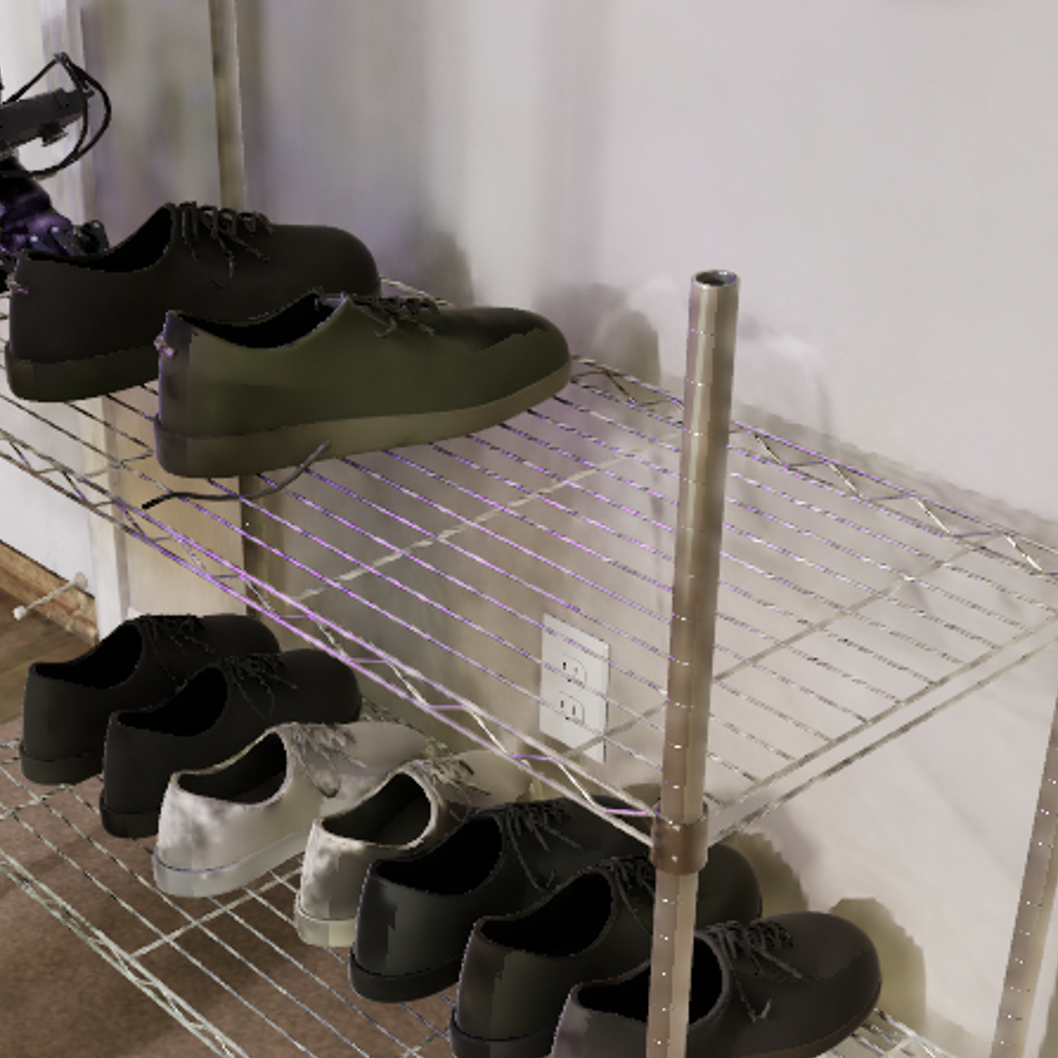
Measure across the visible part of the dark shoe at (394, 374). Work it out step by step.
Physical size ≈ 31.2 cm
Opposite edges: (154, 414), (567, 346)
Size in pixels = √((567 - 154)² + (414 - 346)²) = 419 px
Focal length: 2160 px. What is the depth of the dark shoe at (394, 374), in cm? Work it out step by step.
Depth = focal length × physical size / size in pixels = 2160 × 31.2 / 419 = 160.8 cm
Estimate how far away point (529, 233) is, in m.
1.70
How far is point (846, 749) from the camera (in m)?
1.64
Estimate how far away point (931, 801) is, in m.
1.60
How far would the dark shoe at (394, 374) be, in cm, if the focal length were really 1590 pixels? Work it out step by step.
Depth = focal length × physical size / size in pixels = 1590 × 31.2 / 419 = 118.4 cm
